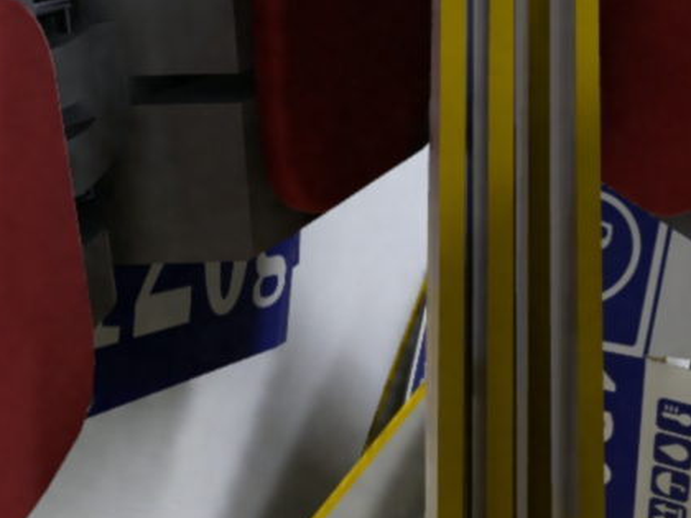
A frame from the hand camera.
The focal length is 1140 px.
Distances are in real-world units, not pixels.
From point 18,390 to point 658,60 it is 6.6 cm.
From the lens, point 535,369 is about 8.1 cm away.
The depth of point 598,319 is 7.6 cm.
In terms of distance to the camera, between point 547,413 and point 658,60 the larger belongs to point 658,60.
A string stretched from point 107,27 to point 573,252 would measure 4.6 cm.
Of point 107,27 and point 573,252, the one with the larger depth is point 107,27.
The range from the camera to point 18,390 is 7.0 cm.
